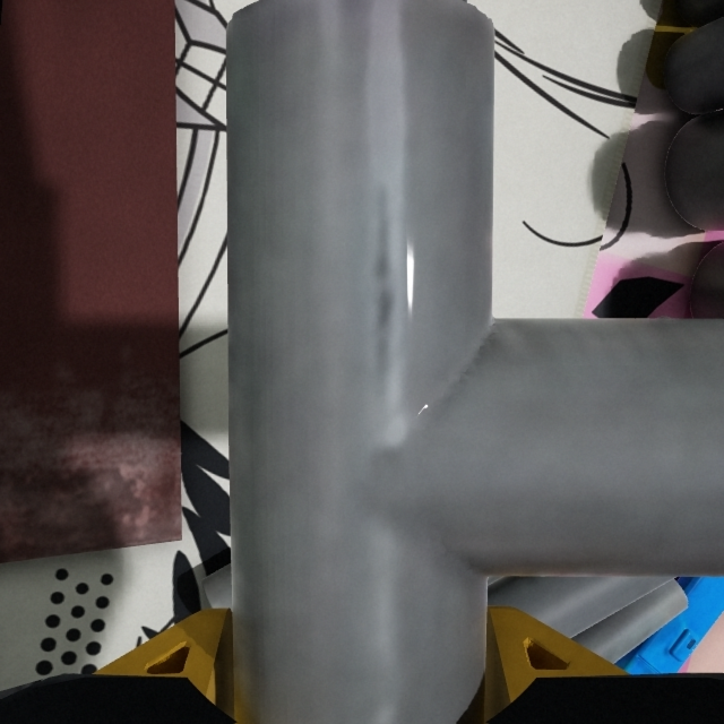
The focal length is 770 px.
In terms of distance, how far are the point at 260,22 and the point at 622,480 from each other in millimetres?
63

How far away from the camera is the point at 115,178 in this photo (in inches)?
8.54

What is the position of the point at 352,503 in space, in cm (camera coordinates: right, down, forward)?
(-0.1, 1.5, 8.4)

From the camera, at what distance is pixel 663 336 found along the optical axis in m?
0.092

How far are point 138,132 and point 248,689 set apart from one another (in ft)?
0.550

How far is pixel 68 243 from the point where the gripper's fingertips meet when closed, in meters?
0.149

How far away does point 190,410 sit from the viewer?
23.4 cm

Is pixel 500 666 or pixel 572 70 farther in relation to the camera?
pixel 572 70

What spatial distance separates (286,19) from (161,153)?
14.7 cm

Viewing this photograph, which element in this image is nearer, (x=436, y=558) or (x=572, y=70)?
(x=436, y=558)

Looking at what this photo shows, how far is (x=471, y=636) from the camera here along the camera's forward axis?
3.65 inches

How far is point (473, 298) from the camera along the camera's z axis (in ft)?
0.290

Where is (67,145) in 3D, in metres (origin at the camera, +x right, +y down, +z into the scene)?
(-0.081, -0.059, 0.212)

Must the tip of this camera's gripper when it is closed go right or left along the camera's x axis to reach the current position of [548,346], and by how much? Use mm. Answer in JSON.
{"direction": "right", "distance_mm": 22}

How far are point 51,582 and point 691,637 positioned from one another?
0.218 m

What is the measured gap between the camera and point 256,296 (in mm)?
87

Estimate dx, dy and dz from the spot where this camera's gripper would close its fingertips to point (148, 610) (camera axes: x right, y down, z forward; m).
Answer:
(-0.065, 0.038, 0.123)

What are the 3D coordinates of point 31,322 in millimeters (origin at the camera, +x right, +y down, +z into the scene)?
(-93, -11, 217)

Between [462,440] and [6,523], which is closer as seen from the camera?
[462,440]

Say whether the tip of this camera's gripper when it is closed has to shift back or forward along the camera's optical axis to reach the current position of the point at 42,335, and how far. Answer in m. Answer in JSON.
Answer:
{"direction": "forward", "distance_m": 0.103}

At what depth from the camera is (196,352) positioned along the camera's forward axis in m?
0.232

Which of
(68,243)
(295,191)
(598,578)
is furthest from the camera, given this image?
(598,578)

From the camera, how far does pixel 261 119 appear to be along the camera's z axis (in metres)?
0.085

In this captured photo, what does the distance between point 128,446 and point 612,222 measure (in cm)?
17.4

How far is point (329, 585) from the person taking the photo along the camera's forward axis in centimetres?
8.5

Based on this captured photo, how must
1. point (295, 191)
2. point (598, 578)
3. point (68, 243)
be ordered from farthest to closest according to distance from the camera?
point (598, 578) > point (68, 243) > point (295, 191)
